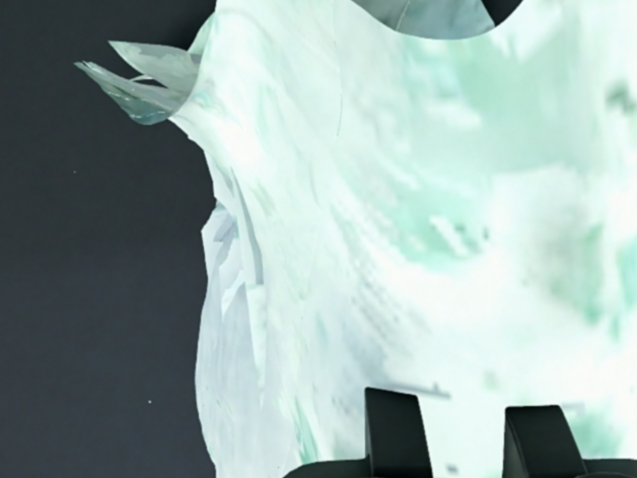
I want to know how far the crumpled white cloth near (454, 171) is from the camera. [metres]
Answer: Around 0.130 metres.
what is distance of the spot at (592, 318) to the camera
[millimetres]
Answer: Around 138 millimetres.
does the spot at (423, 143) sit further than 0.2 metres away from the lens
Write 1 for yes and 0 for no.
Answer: 0
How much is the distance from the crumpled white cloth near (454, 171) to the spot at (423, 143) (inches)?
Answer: Around 0.2 inches.
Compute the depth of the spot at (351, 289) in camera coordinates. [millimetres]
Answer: Around 146 millimetres.
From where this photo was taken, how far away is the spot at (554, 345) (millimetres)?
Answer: Around 137 millimetres.
